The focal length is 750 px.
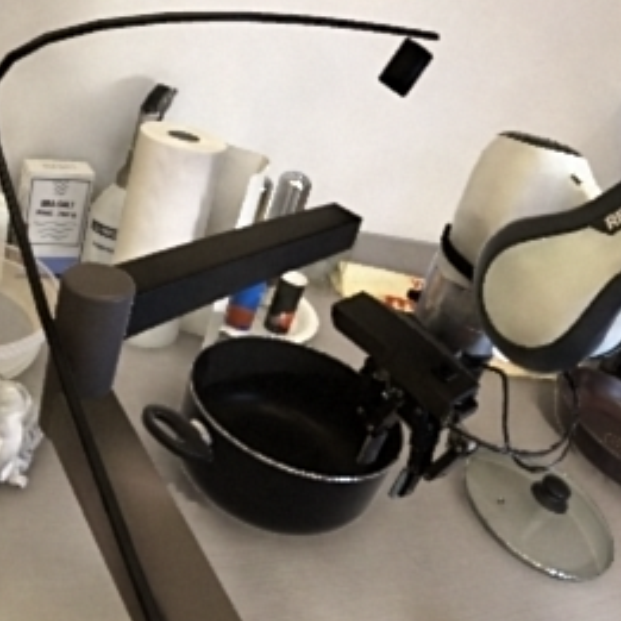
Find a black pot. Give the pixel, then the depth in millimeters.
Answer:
(303, 417), 941 millimeters

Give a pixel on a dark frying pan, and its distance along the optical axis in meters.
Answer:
(612, 408), 1.350 meters

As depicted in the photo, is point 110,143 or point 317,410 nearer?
point 317,410

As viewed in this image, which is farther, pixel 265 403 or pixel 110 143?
pixel 110 143

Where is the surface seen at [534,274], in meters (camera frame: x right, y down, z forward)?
(0.138, -0.025, 0.454)

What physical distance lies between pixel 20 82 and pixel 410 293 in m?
0.64

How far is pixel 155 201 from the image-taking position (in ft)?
2.93

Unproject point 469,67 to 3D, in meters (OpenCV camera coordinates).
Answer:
(0.289, -0.428, 1.275)

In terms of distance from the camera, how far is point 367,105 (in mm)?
1229

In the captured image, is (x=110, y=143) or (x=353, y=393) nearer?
(x=353, y=393)

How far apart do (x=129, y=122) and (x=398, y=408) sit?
0.62 m

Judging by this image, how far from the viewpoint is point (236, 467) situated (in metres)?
0.71

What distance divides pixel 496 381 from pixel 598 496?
0.893 ft

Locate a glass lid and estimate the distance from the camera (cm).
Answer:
[496,486], 95.7 cm

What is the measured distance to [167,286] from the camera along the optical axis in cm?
27.8

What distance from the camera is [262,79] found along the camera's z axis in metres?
1.12

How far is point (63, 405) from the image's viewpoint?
0.23m

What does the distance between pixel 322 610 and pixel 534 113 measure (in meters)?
1.06

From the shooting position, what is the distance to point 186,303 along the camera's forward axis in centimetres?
29.7

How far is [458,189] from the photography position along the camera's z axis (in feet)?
4.65
